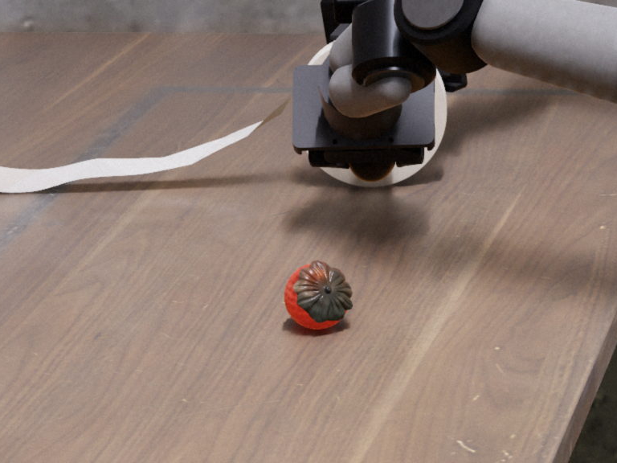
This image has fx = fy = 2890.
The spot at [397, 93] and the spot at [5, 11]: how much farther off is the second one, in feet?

2.9 feet.

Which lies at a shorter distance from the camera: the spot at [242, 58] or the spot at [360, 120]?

The spot at [360, 120].

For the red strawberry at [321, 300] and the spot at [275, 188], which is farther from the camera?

The spot at [275, 188].

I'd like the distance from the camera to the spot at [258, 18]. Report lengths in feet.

9.1 feet.

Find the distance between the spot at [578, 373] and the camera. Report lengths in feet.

5.9 feet.

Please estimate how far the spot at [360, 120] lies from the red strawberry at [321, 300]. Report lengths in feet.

0.7 feet.

